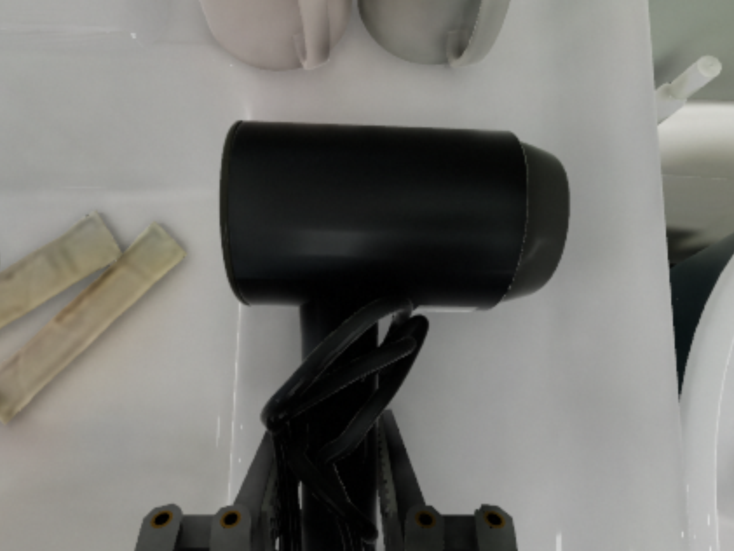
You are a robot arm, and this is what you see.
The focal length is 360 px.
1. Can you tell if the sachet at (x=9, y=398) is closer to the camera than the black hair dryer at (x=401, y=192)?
No
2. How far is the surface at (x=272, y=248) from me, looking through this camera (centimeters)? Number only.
12
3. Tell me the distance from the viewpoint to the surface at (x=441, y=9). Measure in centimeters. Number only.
20
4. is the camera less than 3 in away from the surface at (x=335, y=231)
No
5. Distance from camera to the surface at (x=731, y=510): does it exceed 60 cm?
Yes
